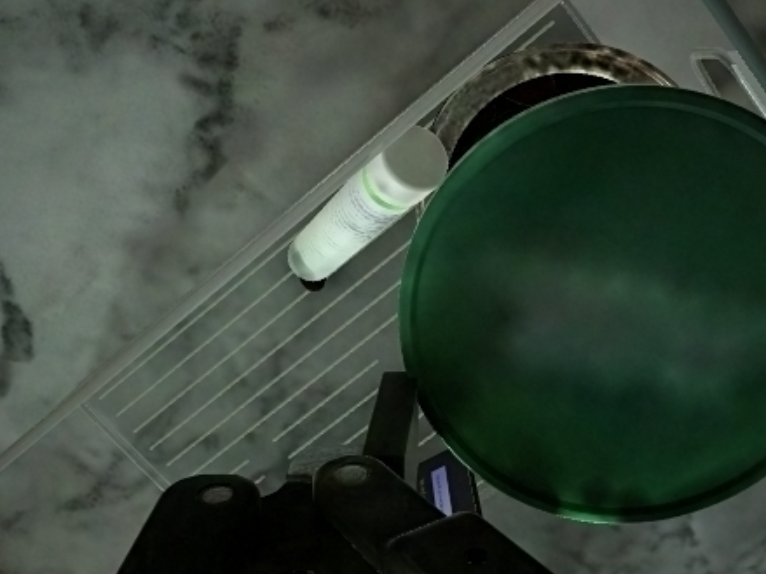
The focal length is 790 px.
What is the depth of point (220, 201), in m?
0.30
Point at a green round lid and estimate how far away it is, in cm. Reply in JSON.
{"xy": [592, 229], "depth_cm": 14.4}
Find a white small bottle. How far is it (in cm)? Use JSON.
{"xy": [341, 241], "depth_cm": 24.9}
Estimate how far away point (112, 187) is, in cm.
29.9
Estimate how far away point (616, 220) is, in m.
0.14
